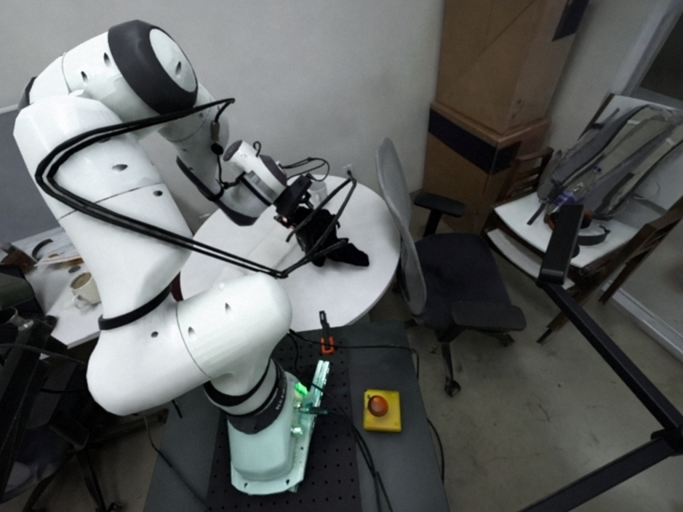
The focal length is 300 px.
- What is the Euclidean distance between the stop button located at (377, 407) and the water bottle located at (586, 181)? Give it in inches. No need to be exact. Format: JSON
- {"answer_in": 51}
- From the camera, how far is the stop button located at (377, 407)? Give it in inches. No need to be exact. Format: JSON
- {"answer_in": 23}
- In this photo, does the office chair located at (440, 302) lie less than 40 in from the point the shot was taken from? Format: JSON
- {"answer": false}
- In this image, is the cardboard box located at (509, 44) over 78 in away from the camera? Format: JSON
- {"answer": false}
